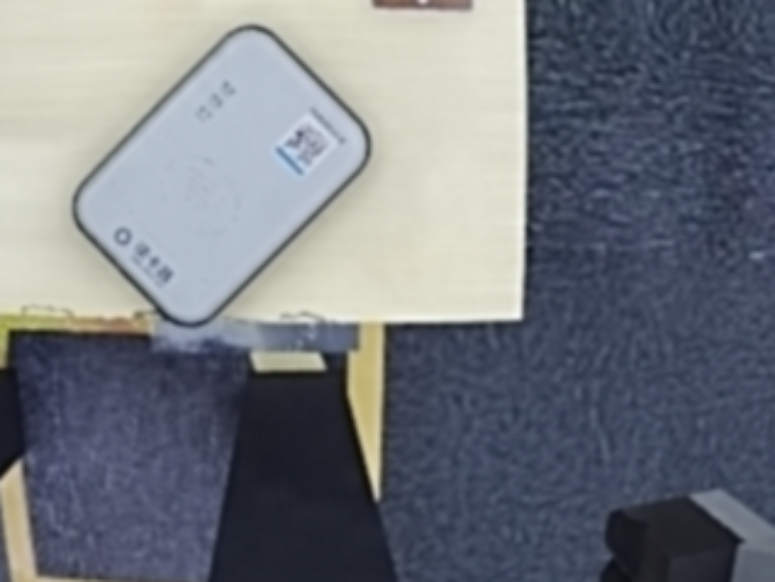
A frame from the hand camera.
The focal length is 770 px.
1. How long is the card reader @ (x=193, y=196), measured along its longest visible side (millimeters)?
Estimated 133 mm.
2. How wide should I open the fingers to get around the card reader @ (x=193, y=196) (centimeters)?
Around 9 cm, I'd say.
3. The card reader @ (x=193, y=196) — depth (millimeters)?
It's about 358 mm away.
